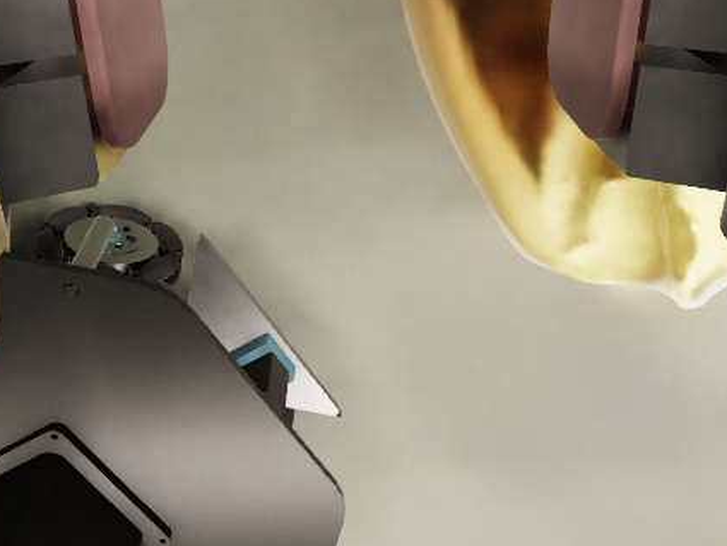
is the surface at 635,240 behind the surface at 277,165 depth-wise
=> no
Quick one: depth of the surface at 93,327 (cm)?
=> around 75.4 cm
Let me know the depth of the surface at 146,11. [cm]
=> around 13.0 cm
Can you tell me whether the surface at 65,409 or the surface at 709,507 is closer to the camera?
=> the surface at 65,409
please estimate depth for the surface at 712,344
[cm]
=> around 110.5 cm
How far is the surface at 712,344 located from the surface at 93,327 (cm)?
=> around 75.9 cm
